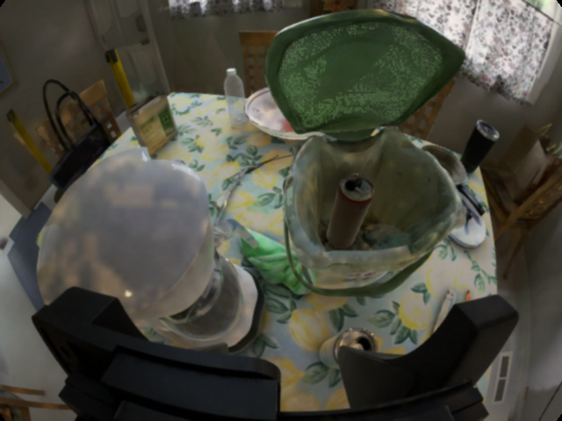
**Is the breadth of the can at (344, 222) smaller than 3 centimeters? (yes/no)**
no

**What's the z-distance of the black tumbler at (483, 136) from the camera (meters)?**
around 0.507 meters

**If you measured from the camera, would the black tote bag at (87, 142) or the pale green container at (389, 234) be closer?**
the pale green container

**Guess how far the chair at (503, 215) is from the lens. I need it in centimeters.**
around 90.7 centimeters

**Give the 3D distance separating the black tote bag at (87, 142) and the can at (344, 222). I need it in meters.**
around 1.043 meters

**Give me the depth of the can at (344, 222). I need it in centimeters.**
around 38.0 centimeters

